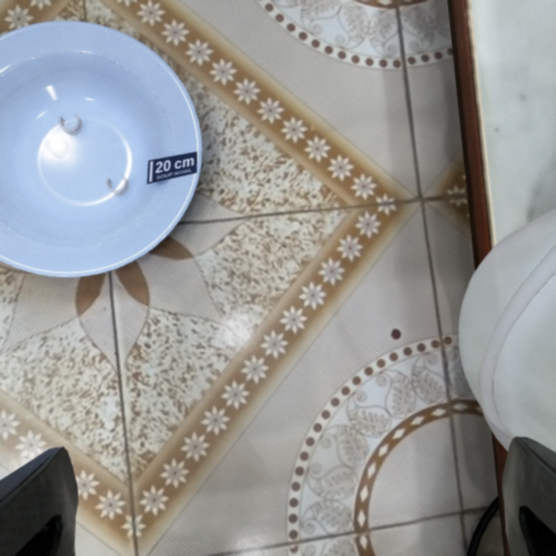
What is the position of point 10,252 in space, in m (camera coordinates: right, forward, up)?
(-0.200, 0.364, 0.019)

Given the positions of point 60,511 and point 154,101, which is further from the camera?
point 154,101

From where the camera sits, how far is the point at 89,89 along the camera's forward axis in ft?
1.319

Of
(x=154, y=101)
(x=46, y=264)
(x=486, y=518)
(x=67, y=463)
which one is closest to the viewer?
(x=67, y=463)

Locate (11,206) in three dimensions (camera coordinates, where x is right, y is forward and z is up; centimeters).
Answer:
(-21.0, 38.5, 5.7)

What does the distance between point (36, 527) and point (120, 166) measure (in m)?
0.365

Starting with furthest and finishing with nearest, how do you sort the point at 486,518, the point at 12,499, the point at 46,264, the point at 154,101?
the point at 486,518, the point at 154,101, the point at 46,264, the point at 12,499

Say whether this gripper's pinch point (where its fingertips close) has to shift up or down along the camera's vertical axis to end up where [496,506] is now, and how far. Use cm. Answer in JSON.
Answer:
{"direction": "down", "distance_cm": 15.9}

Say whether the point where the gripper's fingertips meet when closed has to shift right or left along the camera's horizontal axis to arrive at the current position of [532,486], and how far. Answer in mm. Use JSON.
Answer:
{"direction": "right", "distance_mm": 42}

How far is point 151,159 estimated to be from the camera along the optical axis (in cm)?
40.4

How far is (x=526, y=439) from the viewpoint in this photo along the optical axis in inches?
3.65

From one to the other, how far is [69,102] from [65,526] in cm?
39.2

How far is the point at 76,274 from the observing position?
367 mm

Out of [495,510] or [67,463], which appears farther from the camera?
[495,510]

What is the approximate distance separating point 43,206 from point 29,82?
9.9cm

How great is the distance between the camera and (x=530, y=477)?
3.34 inches

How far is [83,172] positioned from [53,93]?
68 mm

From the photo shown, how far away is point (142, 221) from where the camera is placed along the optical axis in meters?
0.380

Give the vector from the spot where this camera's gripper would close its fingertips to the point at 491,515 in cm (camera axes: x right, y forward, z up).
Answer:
(18.2, 32.3, -16.6)

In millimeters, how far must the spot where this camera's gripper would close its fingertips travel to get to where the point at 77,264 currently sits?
317

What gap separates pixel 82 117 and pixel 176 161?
0.096m

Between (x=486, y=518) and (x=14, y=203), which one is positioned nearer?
(x=14, y=203)

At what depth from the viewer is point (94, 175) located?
404 millimetres

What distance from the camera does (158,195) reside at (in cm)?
38.7

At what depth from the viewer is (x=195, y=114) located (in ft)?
1.261

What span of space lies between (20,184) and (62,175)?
1.31 inches

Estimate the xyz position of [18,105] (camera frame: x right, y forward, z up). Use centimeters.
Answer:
(-20.9, 39.3, 13.9)
